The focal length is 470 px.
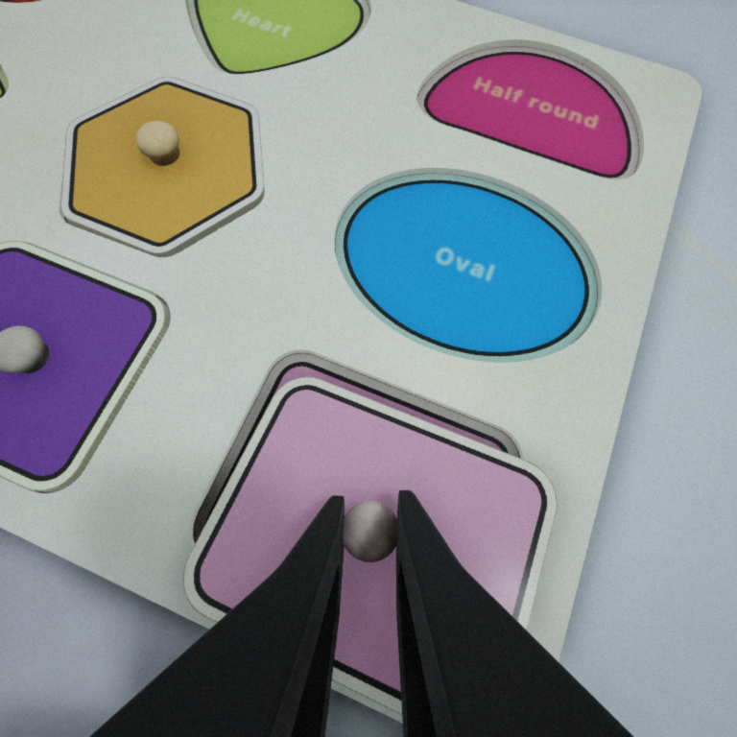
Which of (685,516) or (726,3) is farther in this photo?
(726,3)

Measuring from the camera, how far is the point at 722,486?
135 mm

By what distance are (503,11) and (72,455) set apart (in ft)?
0.742

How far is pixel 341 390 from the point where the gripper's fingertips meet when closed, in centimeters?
3.5

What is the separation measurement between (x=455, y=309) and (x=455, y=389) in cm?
2.7

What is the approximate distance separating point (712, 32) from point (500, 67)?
93 millimetres

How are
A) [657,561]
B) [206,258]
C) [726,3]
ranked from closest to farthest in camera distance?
1. [657,561]
2. [206,258]
3. [726,3]

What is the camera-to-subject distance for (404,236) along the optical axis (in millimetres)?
155

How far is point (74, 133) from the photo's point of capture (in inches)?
6.35

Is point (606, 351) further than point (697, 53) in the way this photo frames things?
No

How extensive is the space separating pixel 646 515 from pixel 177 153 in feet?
0.602

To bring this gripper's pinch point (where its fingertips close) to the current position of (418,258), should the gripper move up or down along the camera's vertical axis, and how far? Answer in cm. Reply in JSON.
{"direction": "up", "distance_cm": 7.0}

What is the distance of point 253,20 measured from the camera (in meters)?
0.184

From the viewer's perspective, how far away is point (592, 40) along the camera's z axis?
18.9 cm

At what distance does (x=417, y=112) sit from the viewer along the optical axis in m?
0.168

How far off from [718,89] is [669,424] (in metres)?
0.139

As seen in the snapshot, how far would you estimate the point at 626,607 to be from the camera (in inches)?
4.88

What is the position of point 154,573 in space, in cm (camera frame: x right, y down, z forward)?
(-5.4, 5.2, 11.9)

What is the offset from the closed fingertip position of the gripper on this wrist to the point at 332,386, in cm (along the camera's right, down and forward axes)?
(-1.0, -2.9, 2.0)

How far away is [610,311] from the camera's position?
14.5cm

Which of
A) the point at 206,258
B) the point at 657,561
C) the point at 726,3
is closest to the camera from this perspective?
the point at 657,561

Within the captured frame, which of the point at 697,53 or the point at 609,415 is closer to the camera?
the point at 609,415

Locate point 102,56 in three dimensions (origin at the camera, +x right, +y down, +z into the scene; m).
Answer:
(-0.098, -0.115, 0.173)

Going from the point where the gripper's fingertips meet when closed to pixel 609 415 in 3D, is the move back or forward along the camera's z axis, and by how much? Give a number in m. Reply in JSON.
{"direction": "forward", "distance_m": 0.025}

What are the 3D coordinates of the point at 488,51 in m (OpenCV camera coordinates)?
(0.046, -0.122, 0.182)

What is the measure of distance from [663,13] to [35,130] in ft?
0.811

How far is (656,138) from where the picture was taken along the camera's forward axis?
0.548ft
